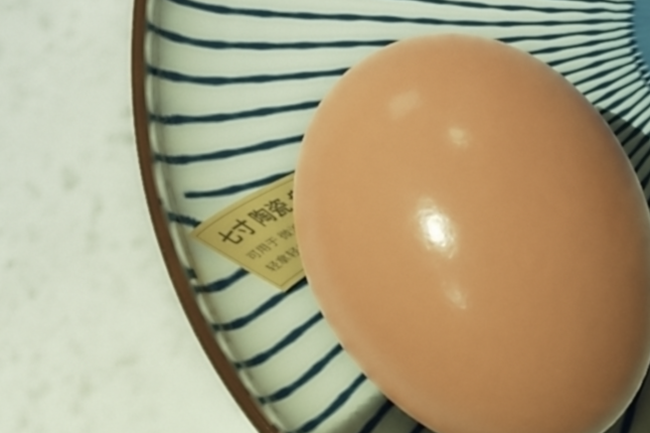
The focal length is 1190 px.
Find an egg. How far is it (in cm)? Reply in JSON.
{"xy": [415, 181], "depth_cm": 13.3}
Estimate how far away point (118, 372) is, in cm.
19.9
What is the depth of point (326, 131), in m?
0.143
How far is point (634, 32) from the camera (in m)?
0.179
